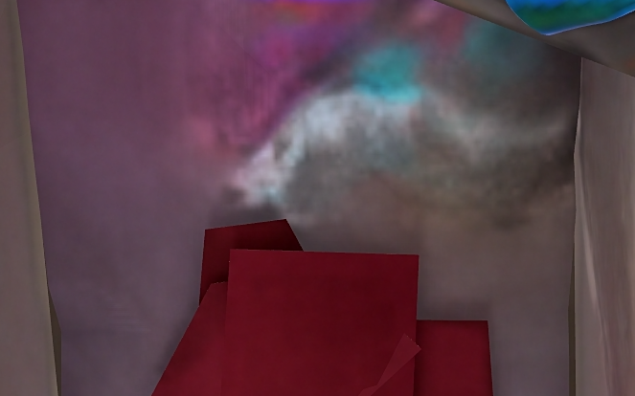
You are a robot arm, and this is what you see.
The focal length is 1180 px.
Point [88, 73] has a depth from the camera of 0.17 m.
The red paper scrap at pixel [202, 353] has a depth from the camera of 0.17 m.
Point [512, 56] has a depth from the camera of 0.17 m.
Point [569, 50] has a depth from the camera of 0.12 m.
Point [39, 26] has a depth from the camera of 0.17 m.
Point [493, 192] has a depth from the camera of 0.17 m.
